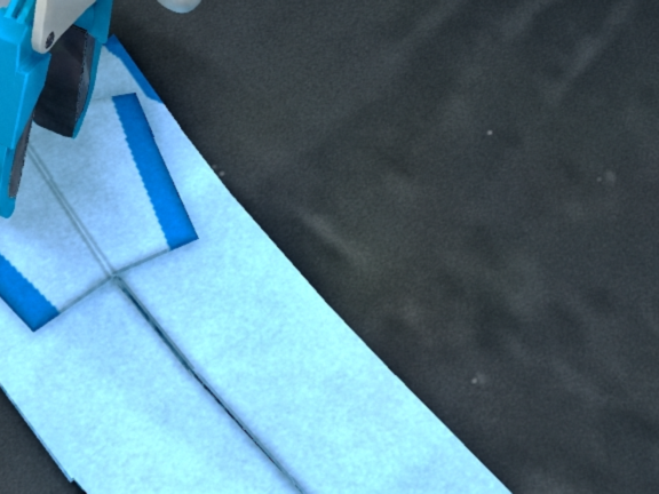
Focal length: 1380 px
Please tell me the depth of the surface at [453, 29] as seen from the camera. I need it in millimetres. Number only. 834
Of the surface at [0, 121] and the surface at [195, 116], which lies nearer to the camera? surface at [0, 121]
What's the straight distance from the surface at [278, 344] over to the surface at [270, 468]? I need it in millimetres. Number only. 67
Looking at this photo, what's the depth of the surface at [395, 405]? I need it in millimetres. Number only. 711
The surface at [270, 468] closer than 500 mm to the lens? Nope
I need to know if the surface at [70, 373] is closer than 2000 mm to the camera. Yep
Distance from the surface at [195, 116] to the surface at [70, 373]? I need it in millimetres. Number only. 174
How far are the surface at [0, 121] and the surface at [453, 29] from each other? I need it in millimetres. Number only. 323
